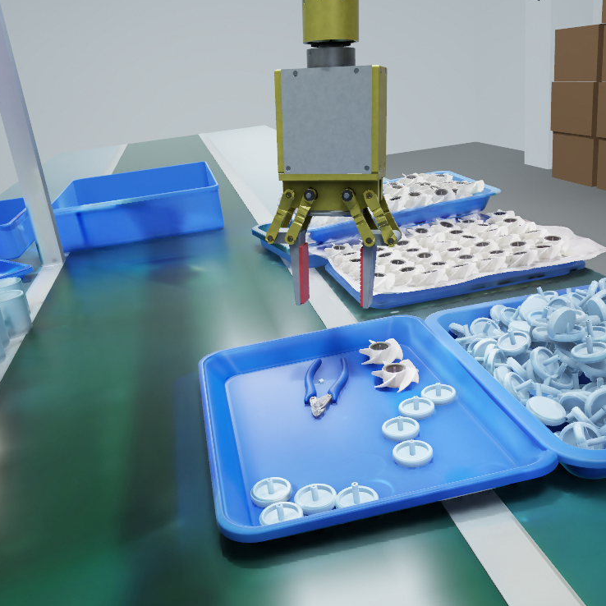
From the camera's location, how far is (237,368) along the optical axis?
29.42 inches

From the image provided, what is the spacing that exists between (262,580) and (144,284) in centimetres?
77.2

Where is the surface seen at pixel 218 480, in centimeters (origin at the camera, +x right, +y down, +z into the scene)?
(-6.4, 13.4, 50.8)

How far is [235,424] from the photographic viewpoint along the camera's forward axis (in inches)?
25.09

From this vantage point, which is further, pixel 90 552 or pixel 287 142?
pixel 287 142

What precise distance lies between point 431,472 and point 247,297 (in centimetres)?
53.8

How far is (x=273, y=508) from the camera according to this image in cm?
49.8

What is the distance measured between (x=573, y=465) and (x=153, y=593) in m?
0.31

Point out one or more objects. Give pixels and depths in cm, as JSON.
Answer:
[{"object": "white sheet", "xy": [586, 250], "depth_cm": 94.3}, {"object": "blue handled nippers", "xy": [315, 406], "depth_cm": 63.5}]

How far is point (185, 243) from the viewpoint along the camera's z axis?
1392mm

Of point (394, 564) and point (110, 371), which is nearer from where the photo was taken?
point (394, 564)

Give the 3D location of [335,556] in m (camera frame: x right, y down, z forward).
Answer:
(0.022, 0.171, 0.452)

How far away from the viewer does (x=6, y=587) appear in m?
0.46

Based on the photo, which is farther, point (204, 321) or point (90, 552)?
point (204, 321)

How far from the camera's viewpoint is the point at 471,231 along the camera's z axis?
1.07 meters

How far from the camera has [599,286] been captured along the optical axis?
722 millimetres

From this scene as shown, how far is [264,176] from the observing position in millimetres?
2138

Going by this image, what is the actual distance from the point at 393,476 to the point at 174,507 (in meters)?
0.17
